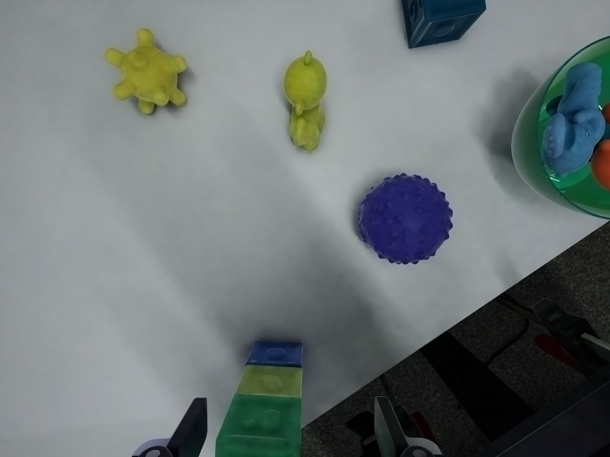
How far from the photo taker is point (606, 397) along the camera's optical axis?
25.9 centimetres

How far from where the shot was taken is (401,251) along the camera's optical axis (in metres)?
0.287

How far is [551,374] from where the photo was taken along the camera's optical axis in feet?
3.316

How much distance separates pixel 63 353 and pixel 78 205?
0.556ft

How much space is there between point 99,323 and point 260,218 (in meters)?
0.218

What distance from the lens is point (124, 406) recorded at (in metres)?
0.377

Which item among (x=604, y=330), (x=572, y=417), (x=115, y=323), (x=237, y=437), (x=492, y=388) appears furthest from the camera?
(x=604, y=330)

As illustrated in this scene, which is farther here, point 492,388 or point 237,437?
point 492,388

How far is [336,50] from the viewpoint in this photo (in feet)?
1.139

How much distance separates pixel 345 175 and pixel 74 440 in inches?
17.10

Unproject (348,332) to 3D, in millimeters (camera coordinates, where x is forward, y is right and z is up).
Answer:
(367, 48, -116)

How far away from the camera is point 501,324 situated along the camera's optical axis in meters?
1.003

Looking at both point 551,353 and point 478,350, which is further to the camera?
point 478,350

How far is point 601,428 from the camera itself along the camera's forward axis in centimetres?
26.1

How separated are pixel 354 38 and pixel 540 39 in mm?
193

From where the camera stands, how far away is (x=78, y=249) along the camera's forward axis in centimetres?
36.6

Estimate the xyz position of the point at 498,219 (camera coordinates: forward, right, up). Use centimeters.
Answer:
(35.6, 21.0, 1.0)

